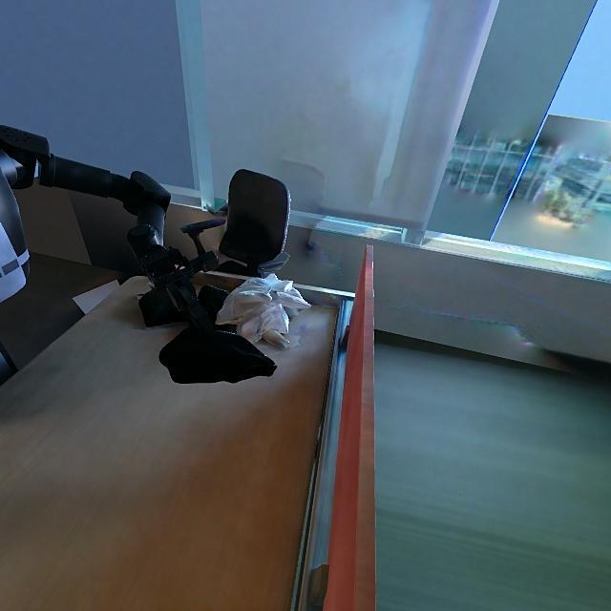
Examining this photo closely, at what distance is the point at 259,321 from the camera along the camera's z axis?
46.30 inches

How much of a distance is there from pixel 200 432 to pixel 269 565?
35.5cm

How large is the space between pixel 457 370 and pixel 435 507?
97.3cm

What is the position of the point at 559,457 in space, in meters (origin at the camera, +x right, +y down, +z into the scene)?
(1.357, 0.812, 1.751)

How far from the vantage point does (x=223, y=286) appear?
4.735 ft

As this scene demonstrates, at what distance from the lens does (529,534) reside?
1.433m

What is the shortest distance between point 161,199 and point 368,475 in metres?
0.964

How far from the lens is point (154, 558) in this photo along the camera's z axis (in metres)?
0.653

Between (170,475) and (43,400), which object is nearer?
(170,475)

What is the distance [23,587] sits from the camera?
601 mm

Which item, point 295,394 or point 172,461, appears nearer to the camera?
point 172,461

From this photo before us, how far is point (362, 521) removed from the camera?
38.9cm

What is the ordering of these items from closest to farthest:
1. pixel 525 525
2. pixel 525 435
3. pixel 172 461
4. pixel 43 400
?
pixel 172 461, pixel 43 400, pixel 525 525, pixel 525 435

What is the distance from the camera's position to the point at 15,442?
0.815m

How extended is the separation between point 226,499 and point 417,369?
5.620 feet

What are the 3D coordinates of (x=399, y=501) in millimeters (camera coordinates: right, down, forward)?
(428, 893, 1495)

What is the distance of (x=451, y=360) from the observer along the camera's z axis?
7.535 ft
